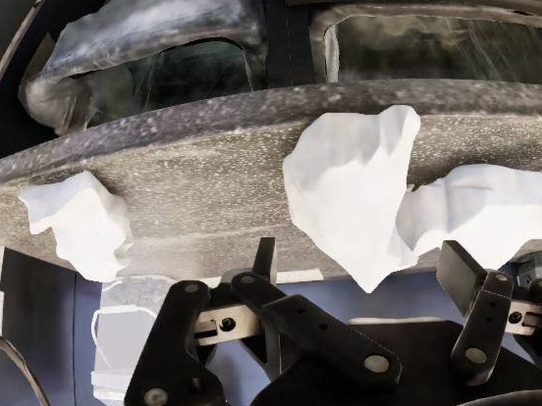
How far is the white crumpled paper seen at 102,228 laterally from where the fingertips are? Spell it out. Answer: One hundred ninety-one millimetres left.
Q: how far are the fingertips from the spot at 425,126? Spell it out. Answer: One hundred ten millimetres.
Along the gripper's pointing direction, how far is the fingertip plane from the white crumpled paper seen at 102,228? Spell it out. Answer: Eighty millimetres.
